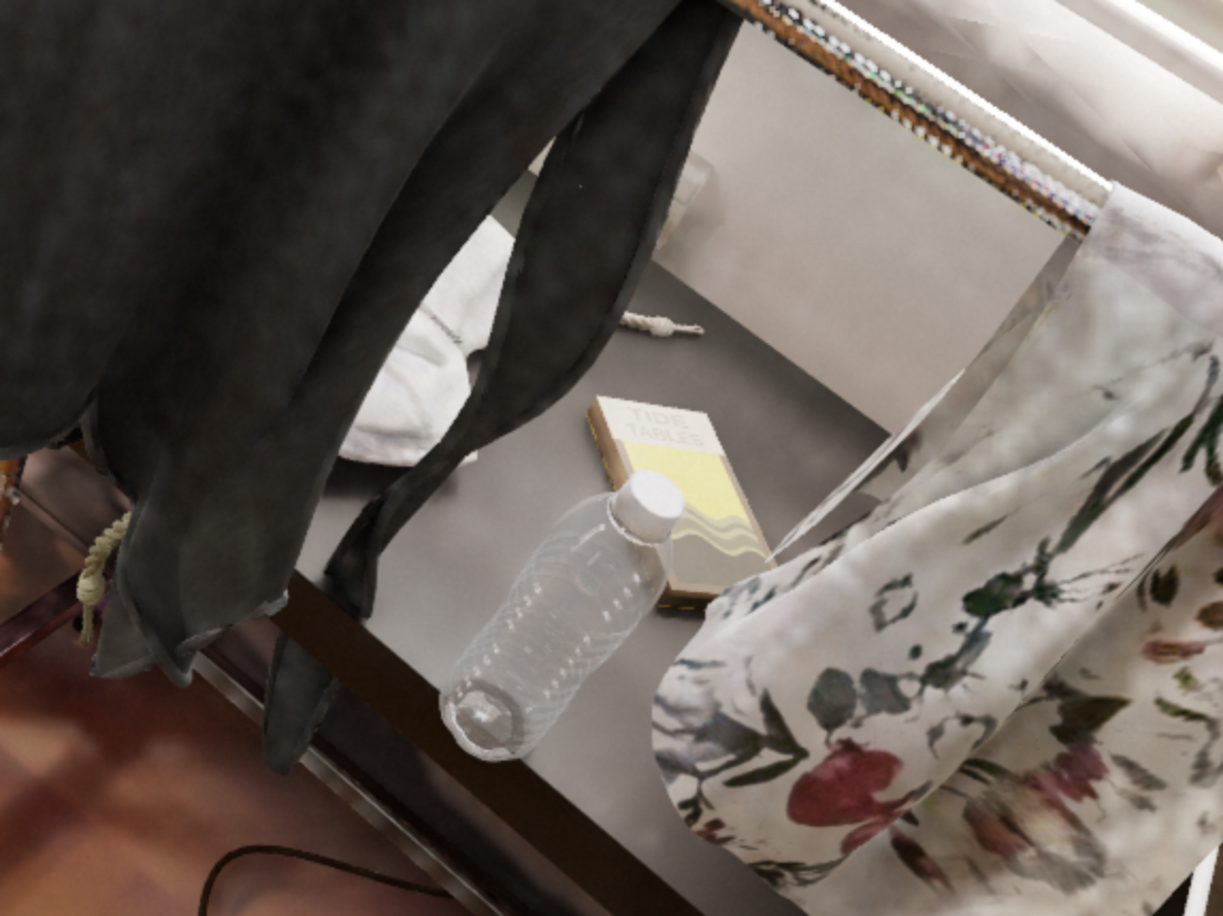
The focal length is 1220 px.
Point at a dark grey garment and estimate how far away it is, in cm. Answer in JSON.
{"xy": [175, 290], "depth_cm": 50.9}
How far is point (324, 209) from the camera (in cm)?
43.5
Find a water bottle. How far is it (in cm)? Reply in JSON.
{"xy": [550, 612], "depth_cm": 58.0}
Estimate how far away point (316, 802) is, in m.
1.110
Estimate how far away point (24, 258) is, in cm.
45.0
